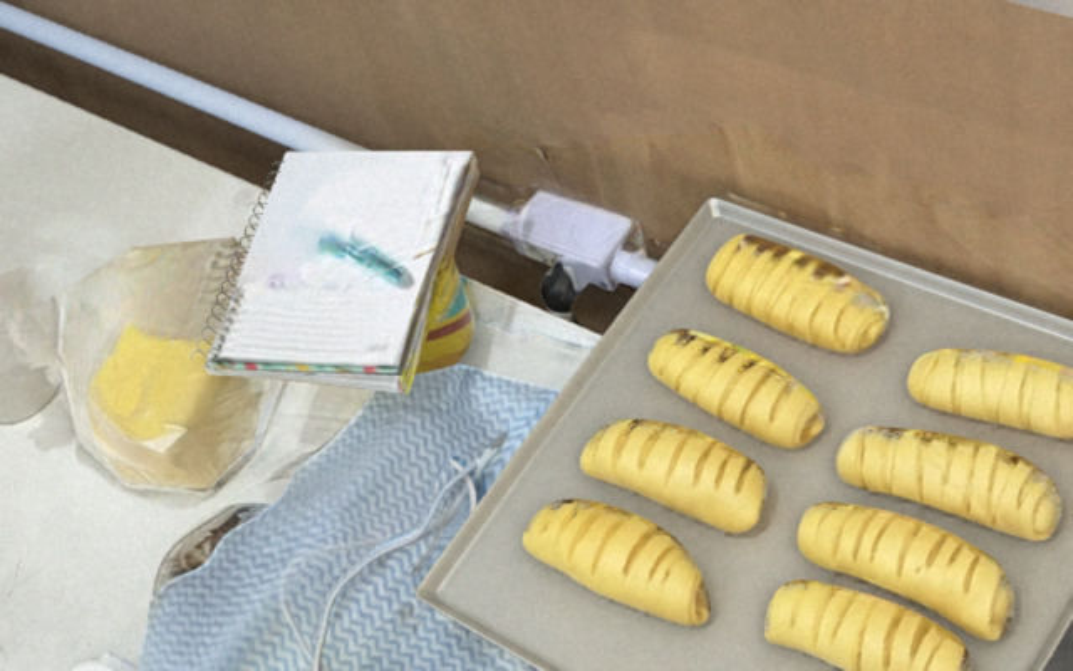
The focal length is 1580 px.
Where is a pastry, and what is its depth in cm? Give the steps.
Position in the image: (716, 490)
Endpoints: (663, 504), (693, 429)
Size in pixels = sqrt((693 - 663)^2 + (504 - 429)^2) = 81 px
Physical size ≈ 5.3 cm
Depth = focal length * physical size / size in pixels = 1580 * 5.3 / 81 = 103.4 cm
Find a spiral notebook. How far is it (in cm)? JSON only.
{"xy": [337, 267], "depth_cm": 118.5}
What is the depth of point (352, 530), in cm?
109.9
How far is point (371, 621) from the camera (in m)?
1.07
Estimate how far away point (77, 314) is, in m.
1.38
